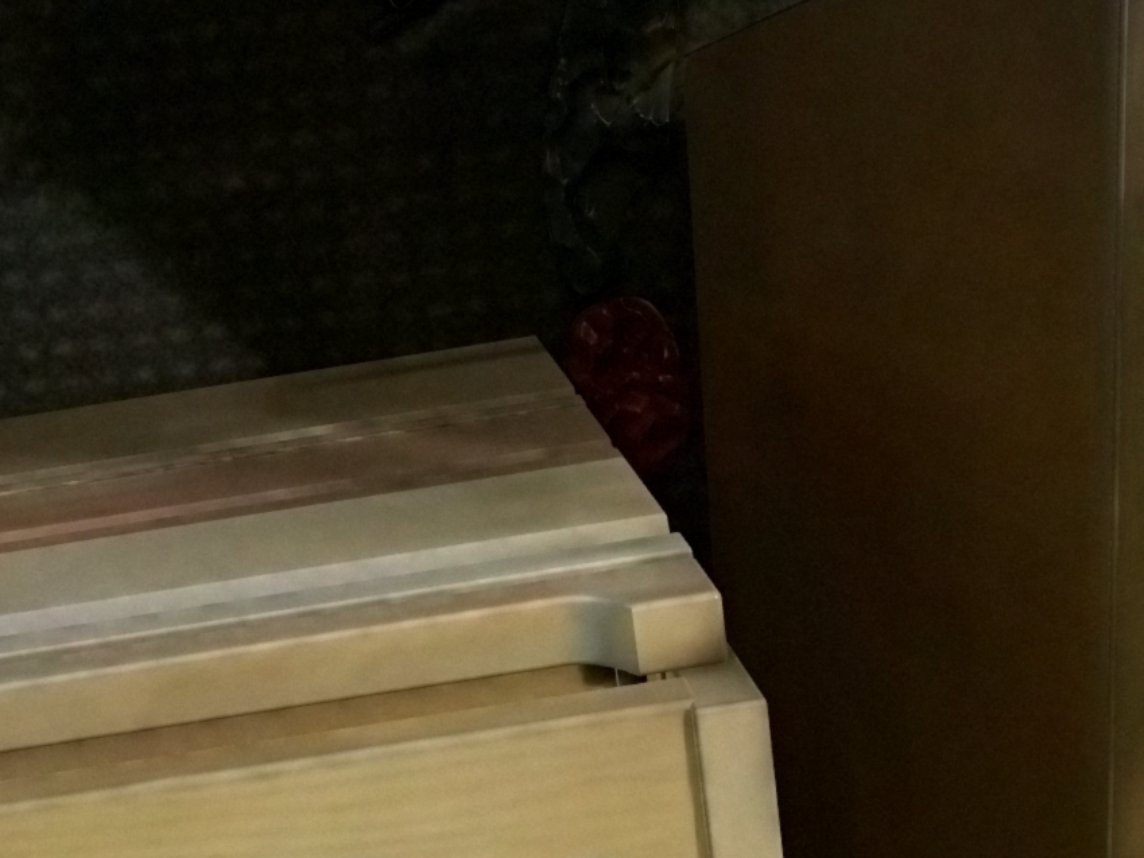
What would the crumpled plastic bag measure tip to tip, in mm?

194 mm

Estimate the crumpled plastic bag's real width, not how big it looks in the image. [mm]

88 mm

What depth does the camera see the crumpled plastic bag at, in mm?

1004 mm

